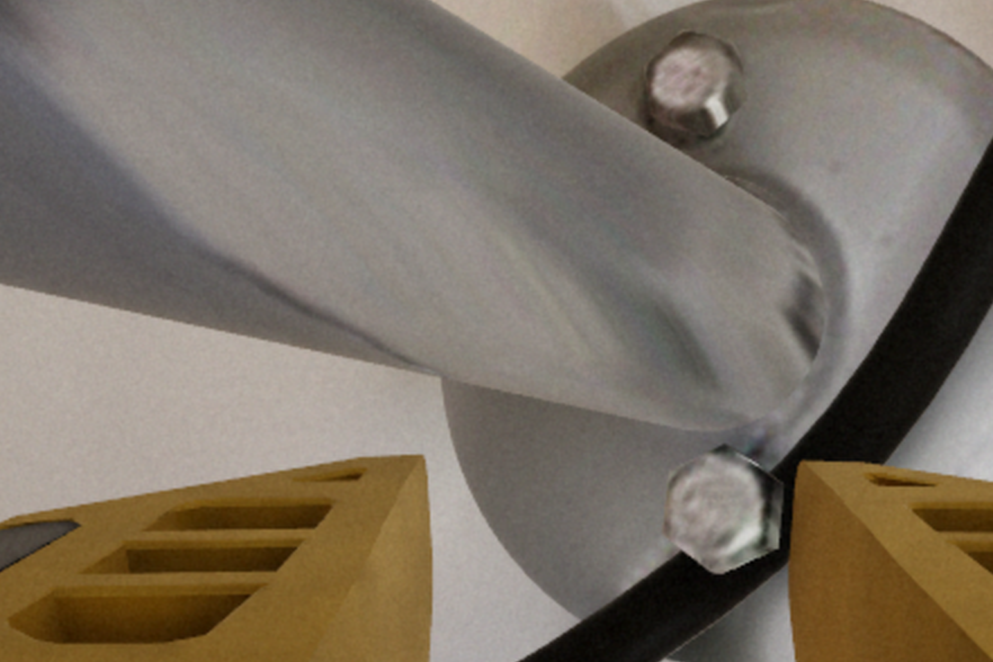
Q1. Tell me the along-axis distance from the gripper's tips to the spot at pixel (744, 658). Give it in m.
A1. roughly 0.015 metres

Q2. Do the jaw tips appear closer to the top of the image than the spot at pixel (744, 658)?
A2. yes

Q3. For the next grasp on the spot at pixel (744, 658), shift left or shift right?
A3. right

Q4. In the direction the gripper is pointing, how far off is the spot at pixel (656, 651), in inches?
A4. roughly 0.4 inches

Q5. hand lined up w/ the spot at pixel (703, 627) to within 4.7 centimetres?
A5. yes

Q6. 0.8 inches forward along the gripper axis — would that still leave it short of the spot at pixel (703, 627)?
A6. no

